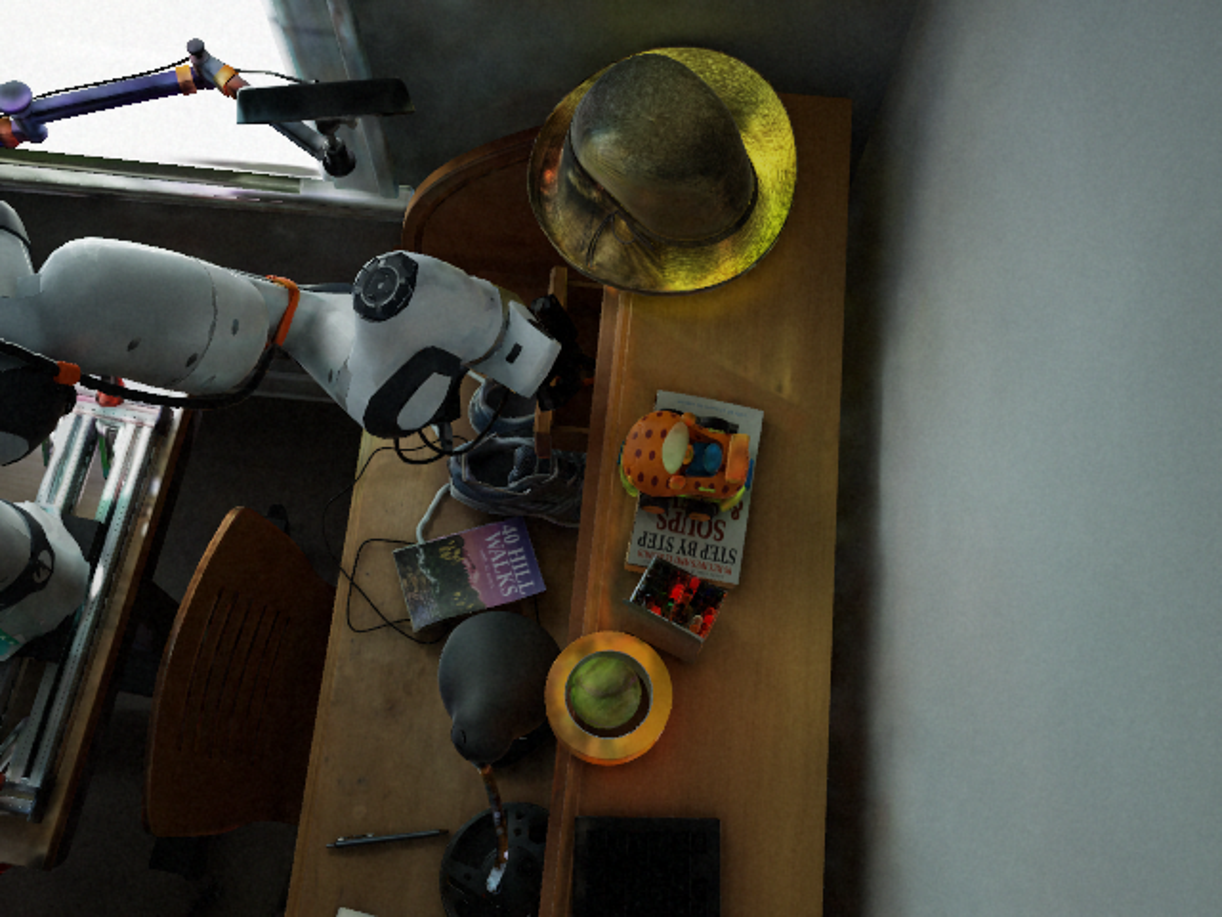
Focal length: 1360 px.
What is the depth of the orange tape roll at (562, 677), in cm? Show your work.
Real span ≈ 11.6 cm
Edges: (608, 632), (608, 766)
Span in pixels = 766 − 632 = 134 px
Distance from the camera = focal length × real span / span in pixels = 1360 × 11.6 / 134 = 117.7 cm
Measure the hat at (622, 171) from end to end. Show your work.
Real span ≈ 28.9 cm
Edges: (526, 171), (797, 171)
Span in pixels = 797 − 526 = 271 px
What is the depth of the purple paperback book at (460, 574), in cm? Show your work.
Real span ≈ 16.8 cm
Edges: (402, 592), (534, 552)
Span in pixels = √((534 − 402)² + (592 − 552)²) = 138 px
Distance from the camera = focal length × real span / span in pixels = 1360 × 16.8 / 138 = 165.6 cm
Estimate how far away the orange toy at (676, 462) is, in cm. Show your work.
Real span ≈ 12.7 cm
Edges: (618, 453), (752, 476)
Span in pixels = √((752 − 618)² + (476 − 453)²) = 136 px
Distance from the camera = focal length × real span / span in pixels = 1360 × 12.7 / 136 = 127.0 cm
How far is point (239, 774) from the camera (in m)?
1.79
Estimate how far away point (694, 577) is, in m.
1.20
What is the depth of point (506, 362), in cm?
133.2
